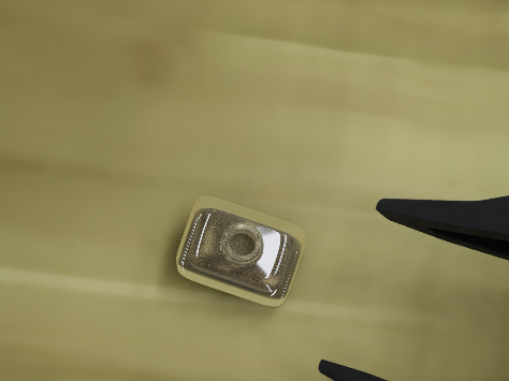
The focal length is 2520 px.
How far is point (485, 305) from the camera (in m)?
0.768
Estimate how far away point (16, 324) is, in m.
0.763
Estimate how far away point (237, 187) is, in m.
0.770
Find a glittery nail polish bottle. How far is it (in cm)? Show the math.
Pixel: (246, 266)
Edge pixels: (183, 232), (296, 270)
Apparent size = √((296 - 183)² + (270 - 232)²) = 119 px
Real size ≈ 3.5 cm
Depth = focal length · real size / apparent size = 2520 · 3.5 / 119 = 74.1 cm
